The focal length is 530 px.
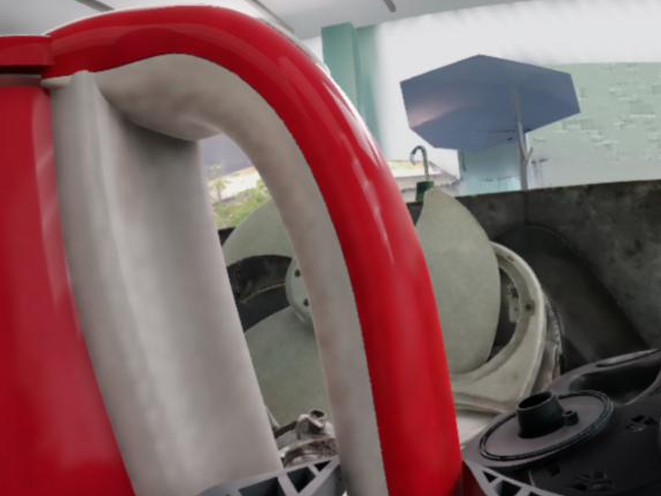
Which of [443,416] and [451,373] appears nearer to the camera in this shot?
[443,416]

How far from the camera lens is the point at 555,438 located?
35.7 centimetres

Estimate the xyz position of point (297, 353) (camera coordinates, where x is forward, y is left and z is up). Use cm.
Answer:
(58.3, 3.7, -11.5)

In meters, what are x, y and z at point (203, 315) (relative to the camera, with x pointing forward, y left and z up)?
(0.129, 0.032, -0.016)

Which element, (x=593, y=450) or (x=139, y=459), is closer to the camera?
(x=139, y=459)

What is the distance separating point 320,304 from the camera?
10.0 cm

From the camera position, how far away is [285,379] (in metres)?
0.573

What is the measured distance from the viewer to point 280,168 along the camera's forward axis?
10.4 centimetres

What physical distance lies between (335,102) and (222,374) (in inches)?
2.73

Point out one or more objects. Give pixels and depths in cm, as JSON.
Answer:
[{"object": "black motor cover", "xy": [528, 438], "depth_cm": 38.1}, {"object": "light grey plastic housing", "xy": [505, 376], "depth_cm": 52.9}]

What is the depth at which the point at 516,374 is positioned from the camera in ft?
1.719

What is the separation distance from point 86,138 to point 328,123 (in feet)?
0.185

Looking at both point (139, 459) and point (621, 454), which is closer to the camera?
point (139, 459)

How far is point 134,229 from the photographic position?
0.116m

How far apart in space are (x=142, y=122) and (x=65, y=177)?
0.023 meters

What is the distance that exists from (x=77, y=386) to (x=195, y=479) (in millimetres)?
33

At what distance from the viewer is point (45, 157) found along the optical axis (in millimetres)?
113

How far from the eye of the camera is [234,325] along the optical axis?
140 millimetres
